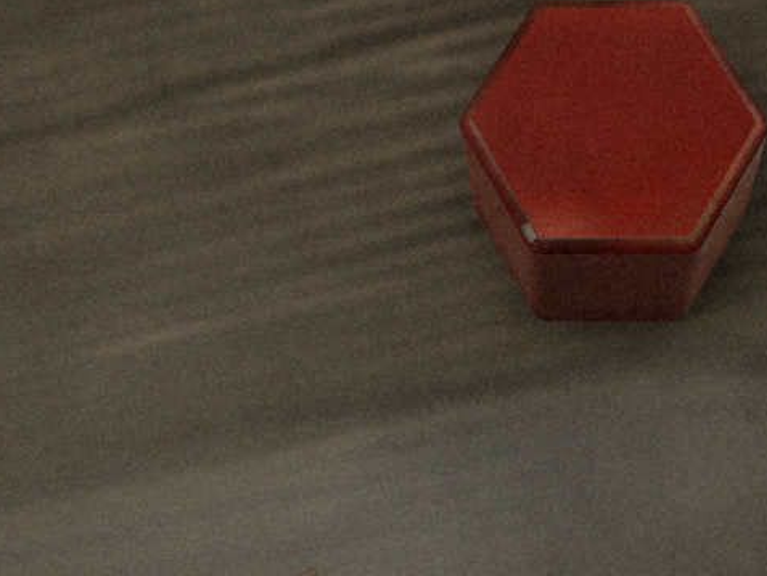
How wide is the red hexagonal prism seen at (615, 129), for grasping purposes?
A. 4.1 centimetres
B. 2.1 centimetres
C. 0.5 centimetres
D. 1.1 centimetres
Answer: A.
